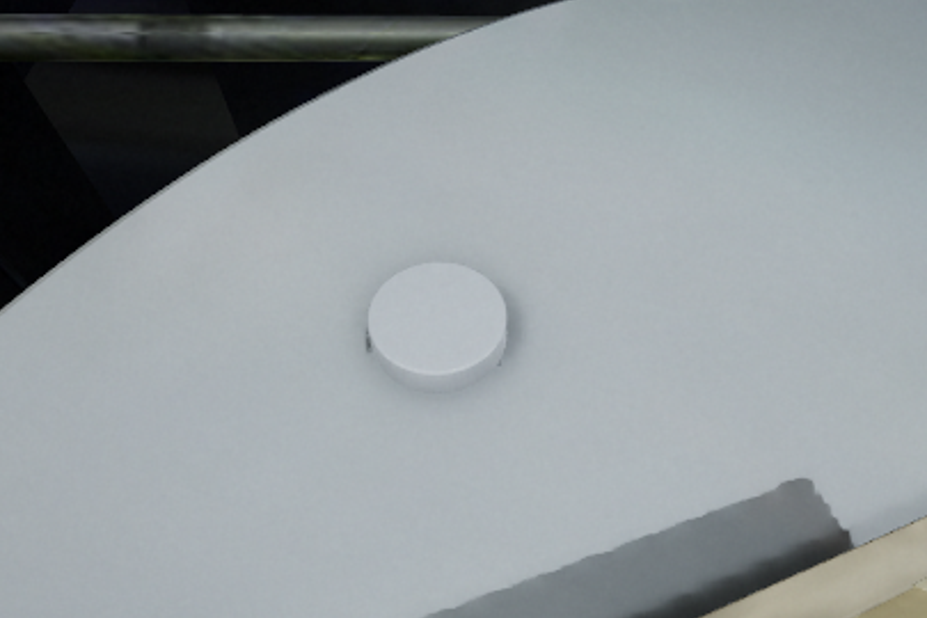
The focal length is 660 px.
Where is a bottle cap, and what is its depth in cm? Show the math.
Location: (431, 328)
Edge pixels: (366, 327), (507, 327)
Size in the image = 507 - 366 = 141 px
Actual size: about 4.0 cm
Distance from the camera = focal length * actual size / size in the image = 660 * 4.0 / 141 = 18.7 cm
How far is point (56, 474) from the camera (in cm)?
16.9
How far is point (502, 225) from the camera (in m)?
0.229
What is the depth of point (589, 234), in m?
0.229
